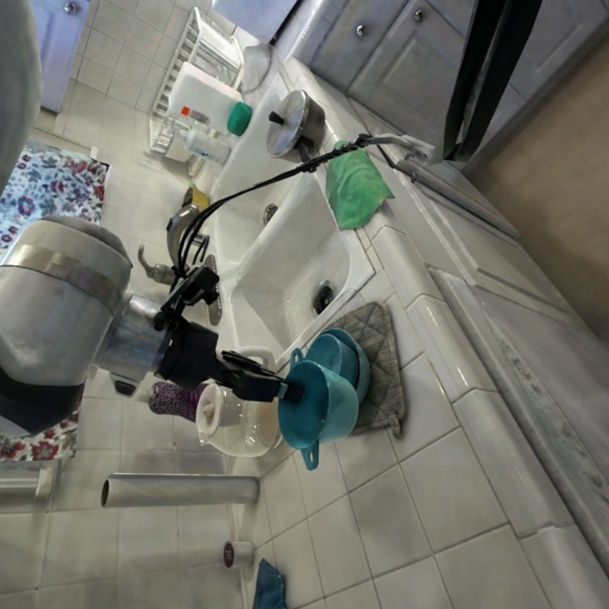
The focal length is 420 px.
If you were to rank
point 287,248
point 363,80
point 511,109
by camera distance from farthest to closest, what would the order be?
1. point 511,109
2. point 363,80
3. point 287,248

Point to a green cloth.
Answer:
(358, 201)

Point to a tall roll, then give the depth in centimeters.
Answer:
(162, 488), 72.4 centimeters

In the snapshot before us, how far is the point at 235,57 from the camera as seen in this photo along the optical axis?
147.1 cm

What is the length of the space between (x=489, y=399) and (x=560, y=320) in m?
0.64

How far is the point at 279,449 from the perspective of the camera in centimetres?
80.7

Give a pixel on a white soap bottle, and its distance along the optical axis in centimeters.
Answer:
(222, 151), 137.7 centimeters

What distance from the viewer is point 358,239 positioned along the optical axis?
75.5cm

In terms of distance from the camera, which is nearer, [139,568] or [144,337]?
[144,337]

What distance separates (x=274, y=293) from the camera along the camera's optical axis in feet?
4.09

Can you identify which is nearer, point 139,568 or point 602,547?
point 602,547

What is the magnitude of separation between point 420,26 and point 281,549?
1366 mm

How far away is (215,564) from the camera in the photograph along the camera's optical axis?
2.671ft

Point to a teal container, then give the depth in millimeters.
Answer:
(305, 427), 516 millimeters

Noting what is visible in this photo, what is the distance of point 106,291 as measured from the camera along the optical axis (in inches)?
13.62

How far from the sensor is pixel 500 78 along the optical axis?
6.6cm

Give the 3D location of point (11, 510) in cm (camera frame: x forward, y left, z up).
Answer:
(68.5, 47.9, -33.8)

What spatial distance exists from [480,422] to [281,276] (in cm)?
80.0

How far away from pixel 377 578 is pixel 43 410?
0.49m

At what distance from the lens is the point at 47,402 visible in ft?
0.98

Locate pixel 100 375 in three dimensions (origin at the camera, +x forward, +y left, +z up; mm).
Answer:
(923, 450, -156)
